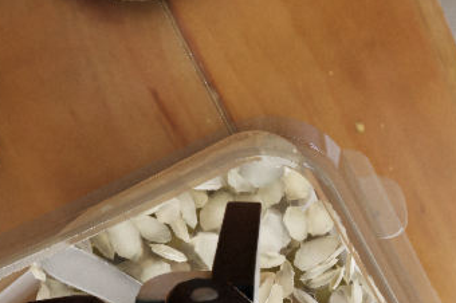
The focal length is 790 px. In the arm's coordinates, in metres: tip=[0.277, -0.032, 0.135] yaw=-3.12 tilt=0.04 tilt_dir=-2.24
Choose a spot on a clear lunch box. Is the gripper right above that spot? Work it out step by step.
Clear lunch box: pixel (376, 251)
Where the gripper would land: (370, 97)
Gap right in the image: about -0.003 m
Gap up in the image: about -0.030 m
Image right, in the arm's axes = (cos(yaw), sin(yaw)) = (cos(-3.12), sin(-3.12)) = (-1.000, -0.022)
Image up, in the arm's axes = (-sin(yaw), cos(yaw)) = (0.022, -1.000)
Move = gap right * image right + gap up * image up = -0.003 * (-1.000, -0.022) + (-0.030) * (0.022, -1.000) = (0.002, 0.030) m
New position = tip + move = (0.277, -0.032) + (0.002, 0.030) = (0.279, -0.002) m
Distance to move = sqrt(0.002^2 + 0.030^2) = 0.030 m
Lined up (within 0.02 m)? 0.030 >= 0.02, so no
